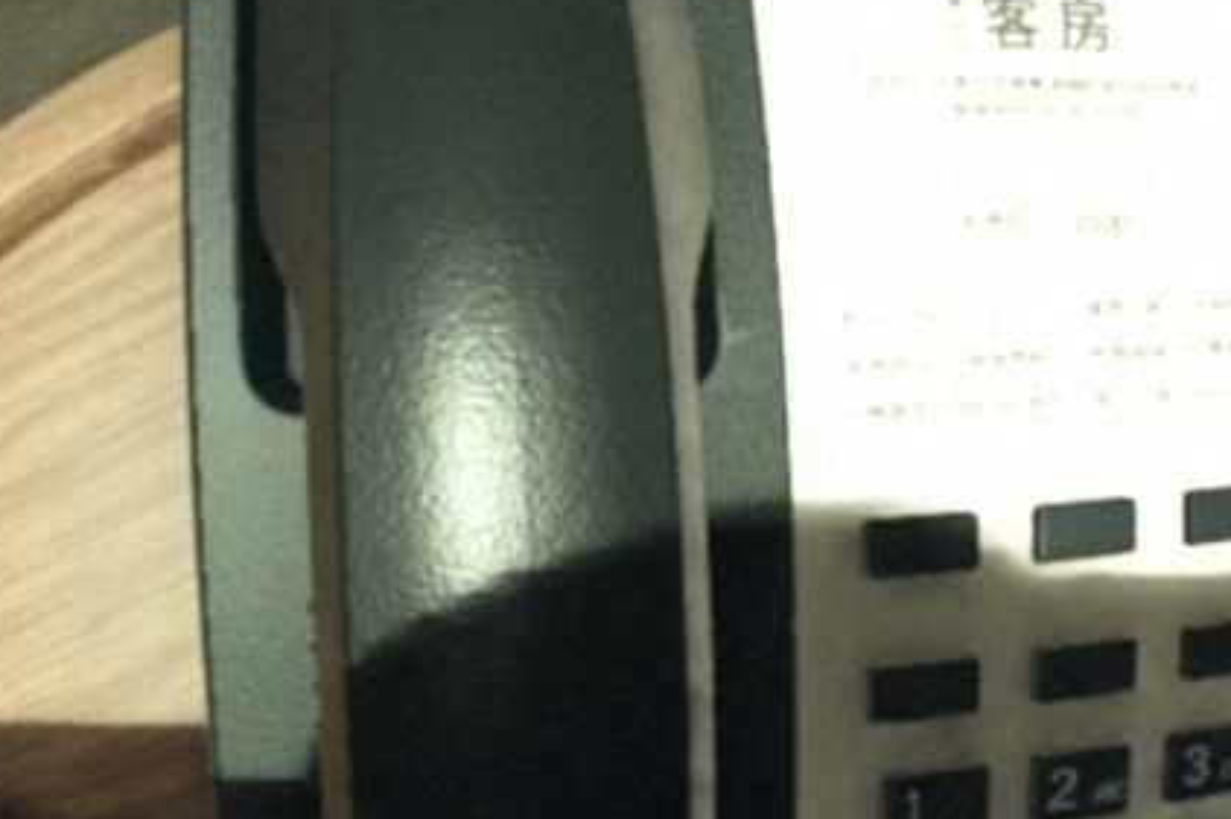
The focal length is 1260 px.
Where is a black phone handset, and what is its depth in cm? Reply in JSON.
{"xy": [488, 668], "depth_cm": 9.8}
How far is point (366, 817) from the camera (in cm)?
10.0
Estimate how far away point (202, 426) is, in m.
0.141
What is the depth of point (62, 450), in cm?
18.5
